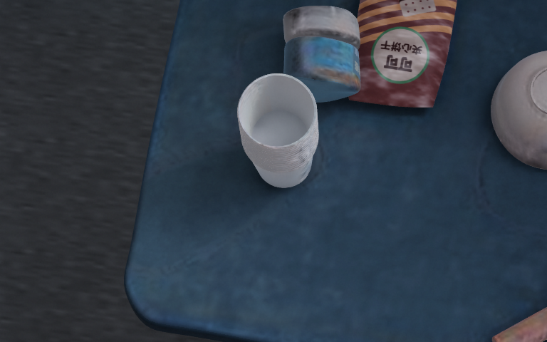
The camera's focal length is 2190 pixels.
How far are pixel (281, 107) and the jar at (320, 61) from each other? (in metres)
Going straight from pixel (281, 107) to the jar at (320, 61) covers 0.06 m.
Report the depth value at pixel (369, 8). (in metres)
From where the picture was taken, pixel (369, 8) is about 2.19 m away.
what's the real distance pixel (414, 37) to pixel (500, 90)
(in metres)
Measured point to point, pixel (414, 37) and pixel (500, 90) are 0.10 m apart.
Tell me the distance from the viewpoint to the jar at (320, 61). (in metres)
In this image, the depth of the jar at (320, 61) is roughly 2.12 m.
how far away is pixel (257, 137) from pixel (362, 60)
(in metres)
A string stretched from pixel (362, 60) to pixel (257, 137) would measure 0.15 m.
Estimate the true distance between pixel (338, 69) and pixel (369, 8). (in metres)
The distance separating pixel (338, 69) and pixel (369, 8) is roughly 0.10 m.
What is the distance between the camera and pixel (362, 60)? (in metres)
The camera is separated from pixel (362, 60) by 2.17 m.
